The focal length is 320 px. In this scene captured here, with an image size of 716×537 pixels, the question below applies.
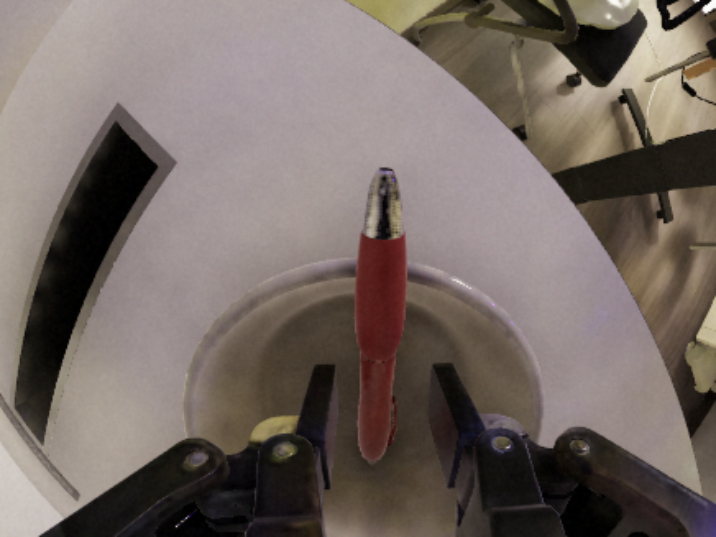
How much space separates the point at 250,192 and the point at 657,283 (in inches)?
65.88

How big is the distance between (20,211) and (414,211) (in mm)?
289

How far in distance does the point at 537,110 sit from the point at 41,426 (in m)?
1.455

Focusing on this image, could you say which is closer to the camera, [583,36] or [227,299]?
[227,299]

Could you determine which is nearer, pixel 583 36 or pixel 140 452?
pixel 140 452

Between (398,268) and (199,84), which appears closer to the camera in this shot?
(398,268)

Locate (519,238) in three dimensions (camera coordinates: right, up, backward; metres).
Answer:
(0.081, 0.016, -0.145)

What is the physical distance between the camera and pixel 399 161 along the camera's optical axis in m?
0.142

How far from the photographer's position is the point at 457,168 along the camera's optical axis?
0.142m

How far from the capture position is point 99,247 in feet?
0.667

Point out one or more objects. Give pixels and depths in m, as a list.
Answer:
- office chair [578,48]: 0.458 m
- red pen [375,431]: 0.108 m

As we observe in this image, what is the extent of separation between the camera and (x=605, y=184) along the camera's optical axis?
1.572ft

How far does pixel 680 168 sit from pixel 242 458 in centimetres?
59.1

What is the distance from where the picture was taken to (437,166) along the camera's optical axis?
14.2 centimetres

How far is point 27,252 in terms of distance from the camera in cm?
14.7

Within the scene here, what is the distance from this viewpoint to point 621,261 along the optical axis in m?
0.998

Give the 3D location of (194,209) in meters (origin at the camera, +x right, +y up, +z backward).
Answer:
(-0.083, 0.031, -0.145)

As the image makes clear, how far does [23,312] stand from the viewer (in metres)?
0.151
